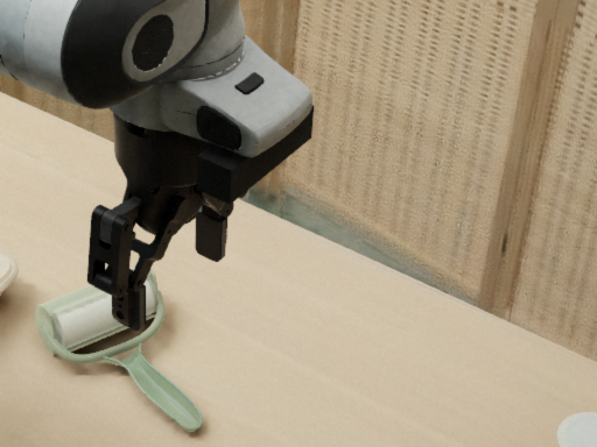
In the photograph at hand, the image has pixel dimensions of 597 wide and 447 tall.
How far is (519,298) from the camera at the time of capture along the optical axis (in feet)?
8.159

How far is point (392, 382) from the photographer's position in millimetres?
1394

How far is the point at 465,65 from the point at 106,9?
1608 millimetres

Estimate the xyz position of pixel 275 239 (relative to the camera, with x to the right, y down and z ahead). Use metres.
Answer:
(-0.024, 0.017, 1.549)

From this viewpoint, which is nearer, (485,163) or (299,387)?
(299,387)

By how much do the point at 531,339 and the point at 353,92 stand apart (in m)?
1.088

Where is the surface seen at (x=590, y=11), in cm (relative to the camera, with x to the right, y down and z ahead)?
(42.2, -30.8, 211.3)

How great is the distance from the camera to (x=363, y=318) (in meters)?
1.462

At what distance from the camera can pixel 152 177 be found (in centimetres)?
92.0

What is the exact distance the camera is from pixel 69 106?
2.572m

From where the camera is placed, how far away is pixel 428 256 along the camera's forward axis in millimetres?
2576

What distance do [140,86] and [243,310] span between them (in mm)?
692

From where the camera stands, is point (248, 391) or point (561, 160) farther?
point (561, 160)

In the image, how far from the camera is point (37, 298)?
1.456 meters

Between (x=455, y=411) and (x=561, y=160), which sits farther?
(x=561, y=160)

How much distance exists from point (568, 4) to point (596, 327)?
544 millimetres

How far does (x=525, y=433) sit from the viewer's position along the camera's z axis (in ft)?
4.439

